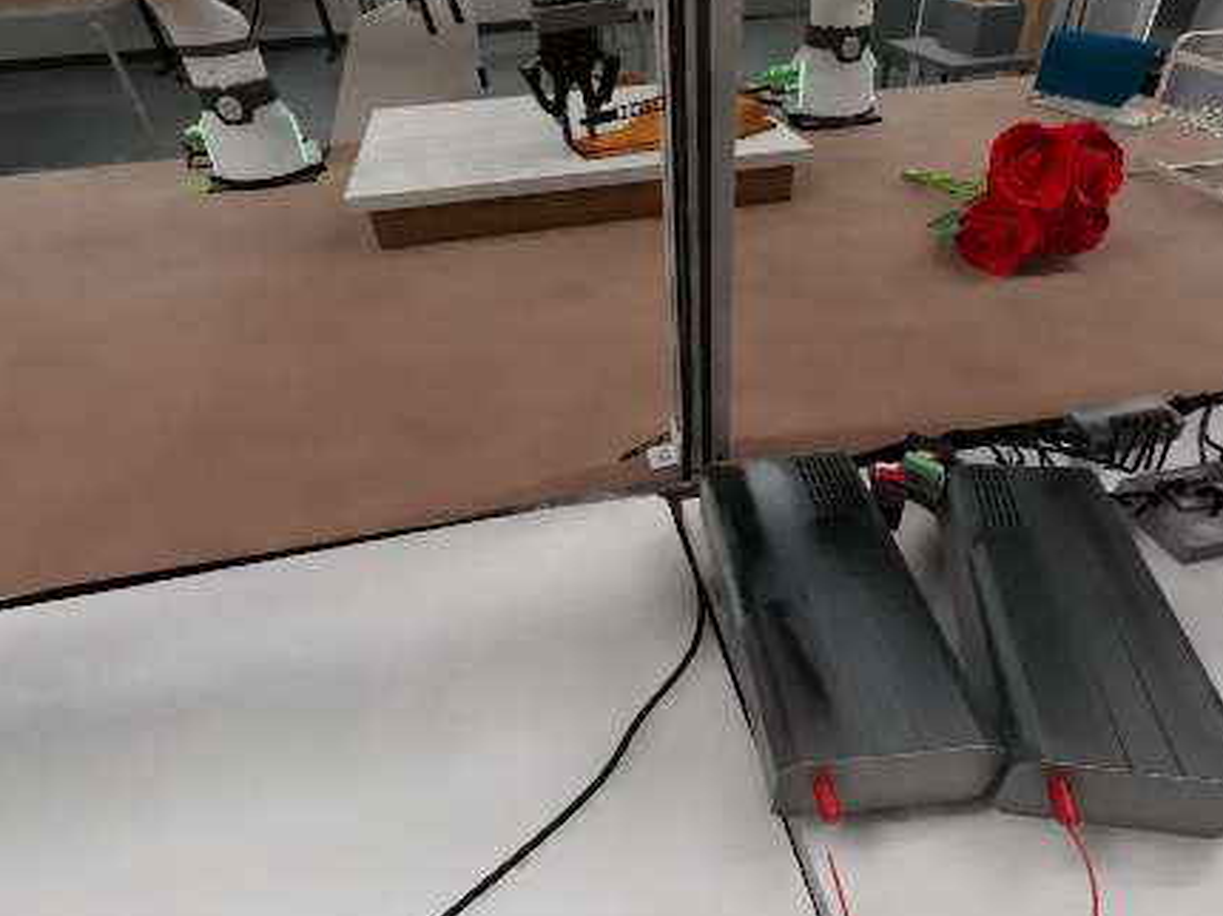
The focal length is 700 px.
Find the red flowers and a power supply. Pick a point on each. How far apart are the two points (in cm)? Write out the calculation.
Red flowers: pixel (1056, 174), depth ≈ 78.2 cm
Power supply: pixel (1059, 541), depth ≈ 44.6 cm
Difference across the image ≈ 43.2 cm
Depth difference = 78.2 − 44.6 = 33.6 cm
Distance = √(difference across the image² + depth difference²) = √(43.2² + 33.6²) = 54.7 cm
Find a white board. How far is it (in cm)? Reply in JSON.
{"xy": [513, 140], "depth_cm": 106.9}
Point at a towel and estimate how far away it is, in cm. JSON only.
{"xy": [1062, 61], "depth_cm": 134.8}
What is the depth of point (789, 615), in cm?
40.8
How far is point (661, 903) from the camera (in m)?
0.350
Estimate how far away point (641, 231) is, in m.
0.992
